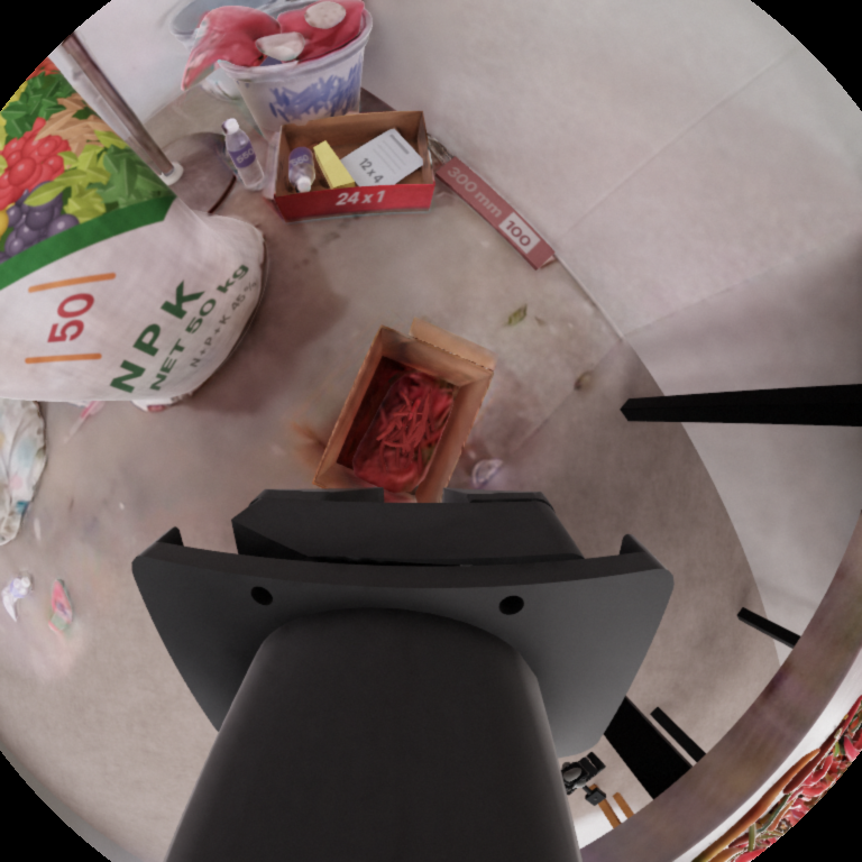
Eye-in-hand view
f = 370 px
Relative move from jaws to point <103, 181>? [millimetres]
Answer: 326mm to the left / 265mm up / 115mm forward
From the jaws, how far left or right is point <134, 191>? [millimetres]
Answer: 310mm to the left
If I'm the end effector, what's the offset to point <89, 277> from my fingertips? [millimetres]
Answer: 354mm to the left / 166mm up / 132mm forward
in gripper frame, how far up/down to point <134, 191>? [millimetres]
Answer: 259mm up
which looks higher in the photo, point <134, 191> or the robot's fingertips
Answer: point <134, 191>
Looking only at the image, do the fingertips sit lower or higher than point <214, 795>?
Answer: higher
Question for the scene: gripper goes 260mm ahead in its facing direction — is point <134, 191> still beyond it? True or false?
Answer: false
